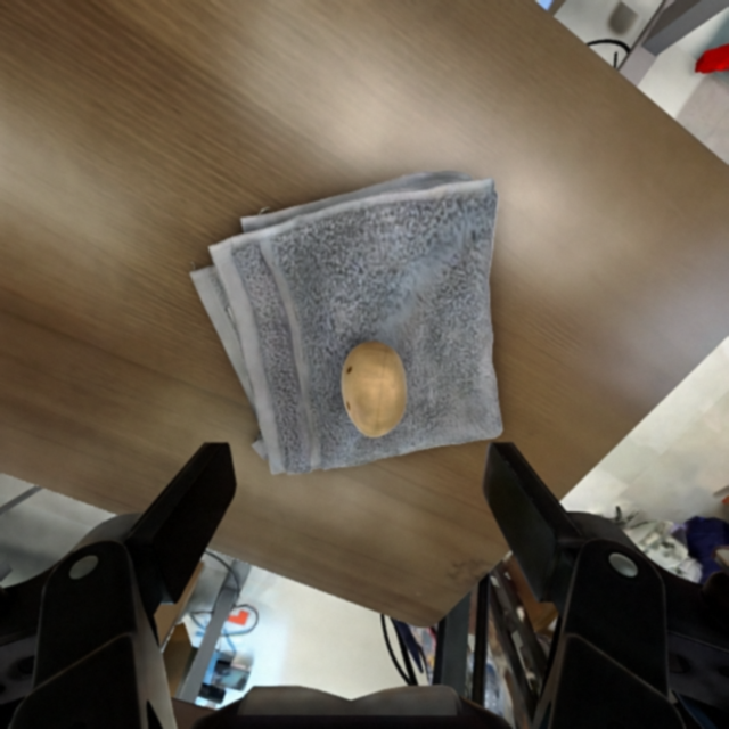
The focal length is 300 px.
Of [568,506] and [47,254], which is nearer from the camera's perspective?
[47,254]

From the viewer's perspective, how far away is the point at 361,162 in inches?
6.78

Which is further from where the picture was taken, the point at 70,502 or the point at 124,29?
the point at 70,502

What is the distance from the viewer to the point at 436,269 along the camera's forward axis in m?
0.17

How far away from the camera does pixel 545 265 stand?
0.19 m

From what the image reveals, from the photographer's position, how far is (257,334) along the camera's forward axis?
190mm

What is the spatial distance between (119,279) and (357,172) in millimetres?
170

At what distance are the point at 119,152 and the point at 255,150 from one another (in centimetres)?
7.9

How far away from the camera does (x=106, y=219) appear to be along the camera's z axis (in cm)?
18.3

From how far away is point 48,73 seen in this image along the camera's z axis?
0.16m

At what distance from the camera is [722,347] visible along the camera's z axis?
0.93m

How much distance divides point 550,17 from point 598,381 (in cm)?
21.6

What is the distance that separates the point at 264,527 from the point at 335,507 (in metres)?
0.07

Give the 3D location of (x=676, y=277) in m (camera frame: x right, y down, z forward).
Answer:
(0.204, -0.057, 0.194)

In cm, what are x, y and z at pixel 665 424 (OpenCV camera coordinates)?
(105.0, 20.8, 103.0)

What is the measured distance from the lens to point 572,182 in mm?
175
